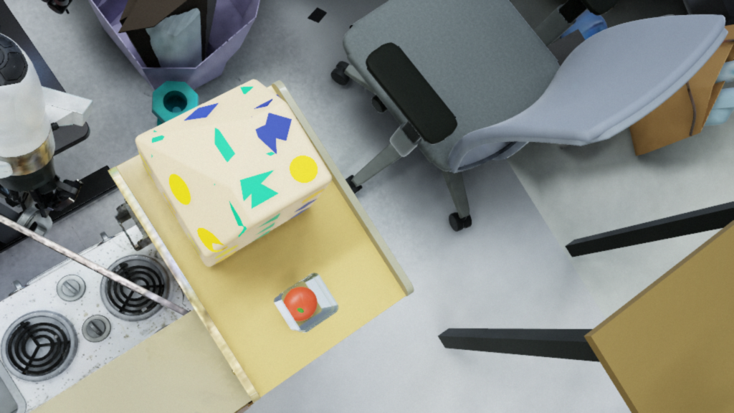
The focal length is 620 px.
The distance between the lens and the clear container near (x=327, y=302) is 0.84 metres.
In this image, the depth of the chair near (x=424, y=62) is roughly 1.62 metres.
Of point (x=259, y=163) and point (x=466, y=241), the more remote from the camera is point (x=466, y=241).
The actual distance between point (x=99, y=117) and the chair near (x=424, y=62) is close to 0.99 metres.
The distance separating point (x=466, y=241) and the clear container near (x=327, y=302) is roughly 1.29 metres.
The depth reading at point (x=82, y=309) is 1.23 metres.
